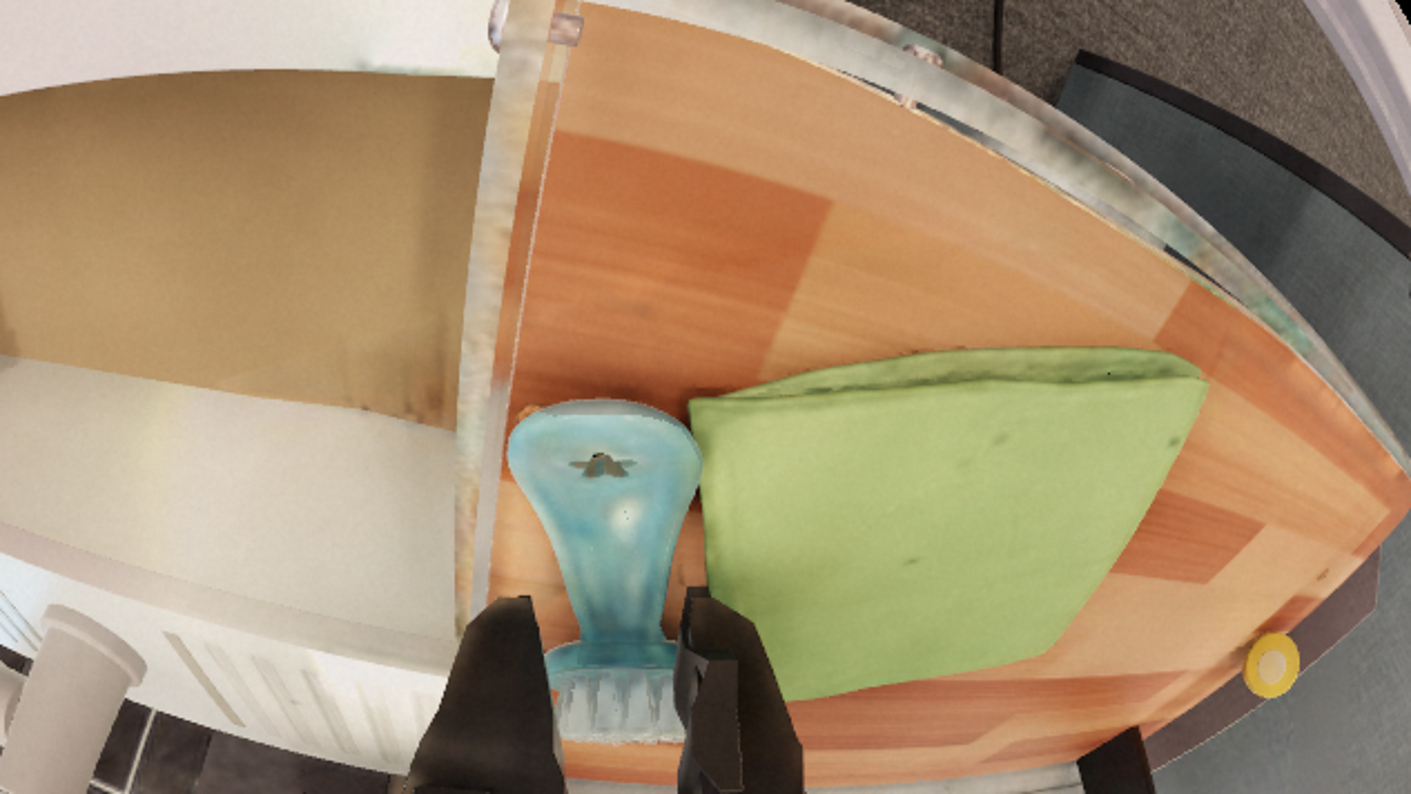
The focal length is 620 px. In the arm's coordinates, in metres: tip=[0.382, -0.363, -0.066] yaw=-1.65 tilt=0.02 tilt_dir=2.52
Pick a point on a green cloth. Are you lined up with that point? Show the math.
Green cloth: pixel (872, 476)
Spot straight below the gripper: (615, 611)
Gap right in the image ≈ 0.043 m
Gap up in the image ≈ 0.030 m
Image right, in the arm's axes = (cos(yaw), sin(yaw)) = (cos(-1.65), sin(-1.65)) = (-0.079, -0.997)
Image up, in the arm's axes = (-sin(yaw), cos(yaw)) = (0.997, -0.079)
Move = gap right * image right + gap up * image up = 0.043 * (-0.079, -0.997) + 0.030 * (0.997, -0.079) = (0.027, -0.045) m
Goal = tip + move = (0.382, -0.363) + (0.027, -0.045) = (0.409, -0.408) m
Length of the move = sqrt(0.027^2 + (-0.045)^2) = 0.052 m
Lined up (within 0.02 m)? 0.052 >= 0.02, so no
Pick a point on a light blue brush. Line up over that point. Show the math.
Light blue brush: pixel (582, 507)
Spot straight below the gripper: (615, 611)
Gap right in the image ≈ -0.005 m
Gap up in the image ≈ 0.024 m
Image right, in the arm's axes = (cos(yaw), sin(yaw)) = (cos(-1.65), sin(-1.65)) = (-0.079, -0.997)
Image up, in the arm's axes = (-sin(yaw), cos(yaw)) = (0.997, -0.079)
Move = gap right * image right + gap up * image up = -0.005 * (-0.079, -0.997) + 0.024 * (0.997, -0.079) = (0.024, 0.003) m
Goal = tip + move = (0.382, -0.363) + (0.024, 0.003) = (0.406, -0.360) m
Length of the move = sqrt(0.024^2 + 0.003^2) = 0.024 m
Lined up already (within 0.02 m)? 0.024 >= 0.02, so no
